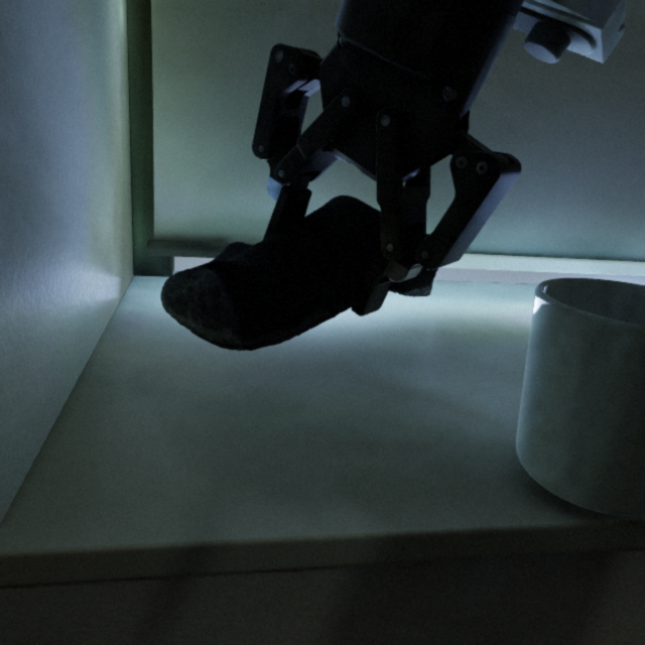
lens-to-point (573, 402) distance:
26.3 centimeters
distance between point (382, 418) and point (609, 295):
14.9 centimeters
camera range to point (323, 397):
38.2 centimeters
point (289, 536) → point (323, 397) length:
14.0 centimeters
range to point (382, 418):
36.0 centimeters
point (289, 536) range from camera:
25.0 centimeters
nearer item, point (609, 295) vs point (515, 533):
point (515, 533)
